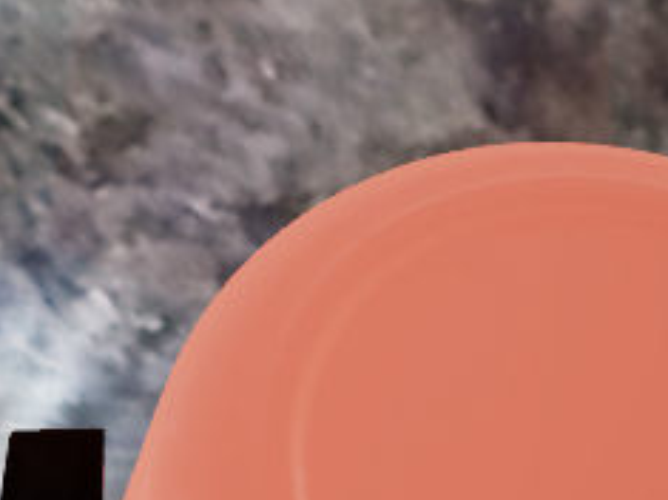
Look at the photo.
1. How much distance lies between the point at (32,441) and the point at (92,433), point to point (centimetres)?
0.5 cm
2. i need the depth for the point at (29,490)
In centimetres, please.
14.5 cm
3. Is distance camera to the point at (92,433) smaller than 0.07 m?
no
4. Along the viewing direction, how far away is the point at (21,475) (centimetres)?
14.7 cm
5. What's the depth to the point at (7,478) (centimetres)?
14.7 cm
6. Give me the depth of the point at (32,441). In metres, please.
0.153 m
